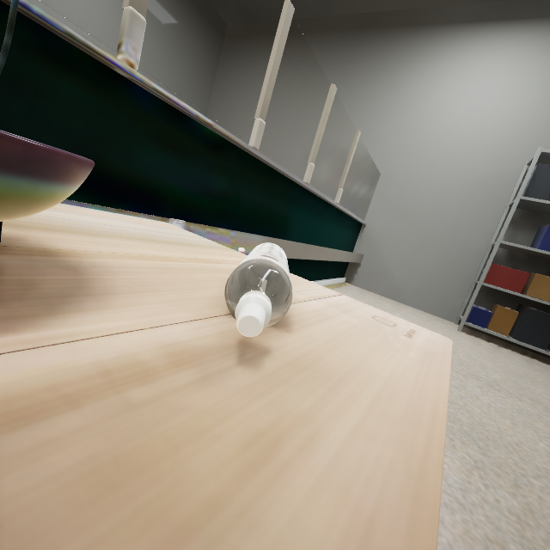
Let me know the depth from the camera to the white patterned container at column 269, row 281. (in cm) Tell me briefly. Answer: It's roughly 17.9cm from the lens.
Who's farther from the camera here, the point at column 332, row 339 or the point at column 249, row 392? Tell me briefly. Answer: I think the point at column 332, row 339.
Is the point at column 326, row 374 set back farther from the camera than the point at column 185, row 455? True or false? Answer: true
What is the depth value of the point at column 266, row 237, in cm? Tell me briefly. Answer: The depth is 152.7cm.
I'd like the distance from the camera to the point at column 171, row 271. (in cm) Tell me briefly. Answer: Depth: 28.2cm.
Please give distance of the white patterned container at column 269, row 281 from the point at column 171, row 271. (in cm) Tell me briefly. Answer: roughly 14.4cm
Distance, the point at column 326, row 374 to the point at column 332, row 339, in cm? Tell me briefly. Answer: Looks like 6.3cm.
